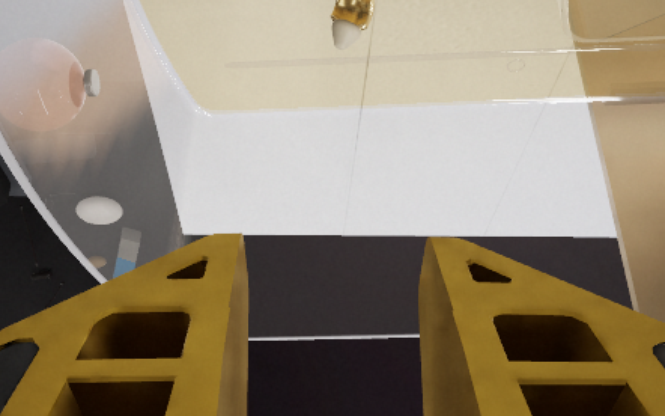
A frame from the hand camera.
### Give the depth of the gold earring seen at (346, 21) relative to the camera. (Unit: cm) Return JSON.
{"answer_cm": 16.1}

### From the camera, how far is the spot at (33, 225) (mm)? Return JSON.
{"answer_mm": 948}

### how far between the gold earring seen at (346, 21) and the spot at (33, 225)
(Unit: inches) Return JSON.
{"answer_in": 34.7}

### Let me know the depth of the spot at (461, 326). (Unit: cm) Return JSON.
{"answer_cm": 8.1}

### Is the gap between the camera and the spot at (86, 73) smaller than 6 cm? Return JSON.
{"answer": false}

